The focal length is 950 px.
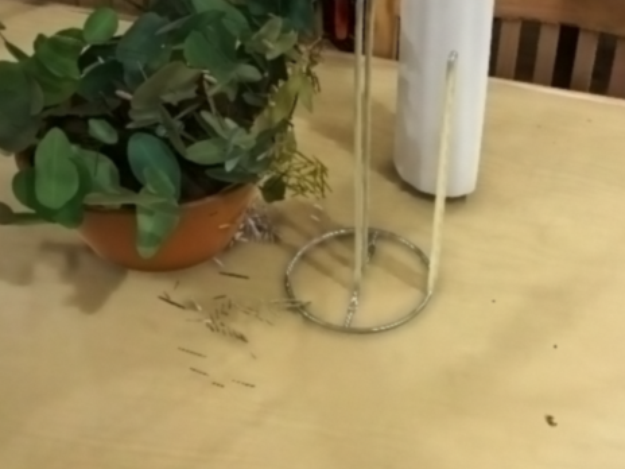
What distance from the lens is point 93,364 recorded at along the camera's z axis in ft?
2.509

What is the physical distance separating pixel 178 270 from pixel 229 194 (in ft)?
0.355

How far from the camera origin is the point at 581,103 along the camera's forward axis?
1.027 metres

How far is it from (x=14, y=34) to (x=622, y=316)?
0.759 meters

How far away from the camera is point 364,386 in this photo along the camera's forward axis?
0.737 meters

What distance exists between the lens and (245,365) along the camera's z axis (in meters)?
0.757

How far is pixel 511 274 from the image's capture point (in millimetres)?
825

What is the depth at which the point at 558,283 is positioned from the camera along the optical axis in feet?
2.671

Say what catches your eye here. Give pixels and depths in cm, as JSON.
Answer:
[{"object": "potted plant", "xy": [187, 178], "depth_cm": 79.0}, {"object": "wire paper towel stand", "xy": [435, 247], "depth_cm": 76.9}]

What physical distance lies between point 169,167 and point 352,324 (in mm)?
191

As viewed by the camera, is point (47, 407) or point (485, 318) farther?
point (485, 318)

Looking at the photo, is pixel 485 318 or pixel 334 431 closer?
pixel 334 431

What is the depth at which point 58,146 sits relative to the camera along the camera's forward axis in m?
0.730

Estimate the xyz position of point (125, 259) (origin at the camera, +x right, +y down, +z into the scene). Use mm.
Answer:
(-153, 21, 822)

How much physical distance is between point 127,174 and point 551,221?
0.382m

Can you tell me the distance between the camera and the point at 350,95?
104.4 centimetres

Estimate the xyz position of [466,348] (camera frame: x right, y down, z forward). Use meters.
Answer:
(0.125, 0.092, 0.762)

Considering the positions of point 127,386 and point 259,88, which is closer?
point 127,386
